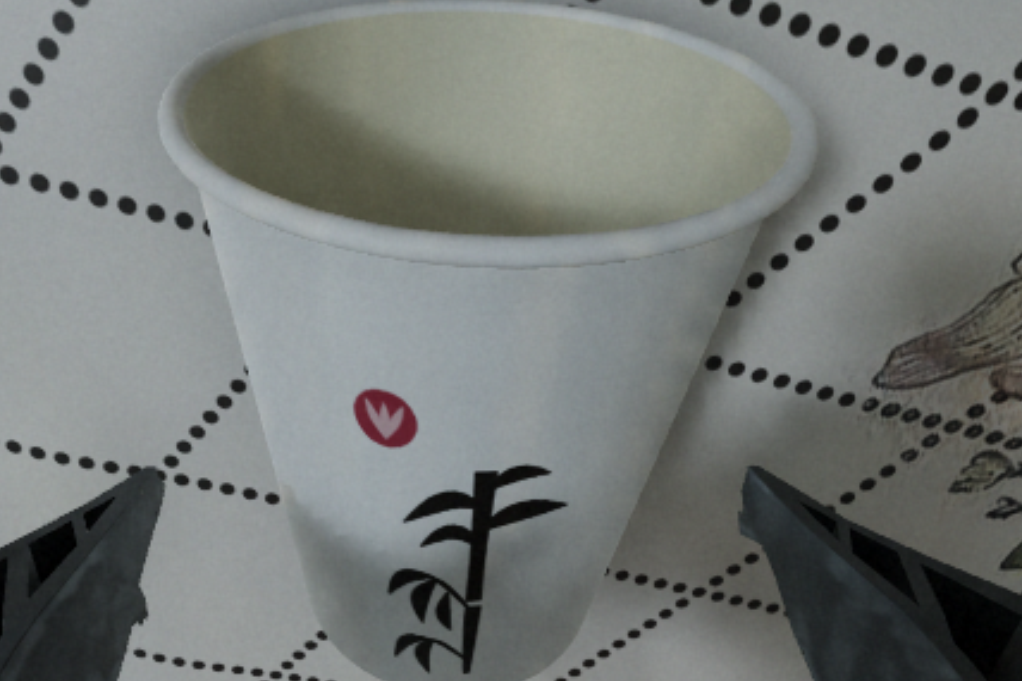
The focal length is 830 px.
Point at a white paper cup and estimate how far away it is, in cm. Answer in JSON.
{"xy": [469, 178], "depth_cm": 13.8}
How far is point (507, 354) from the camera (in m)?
0.08
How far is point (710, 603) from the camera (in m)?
0.20
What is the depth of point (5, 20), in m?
0.13
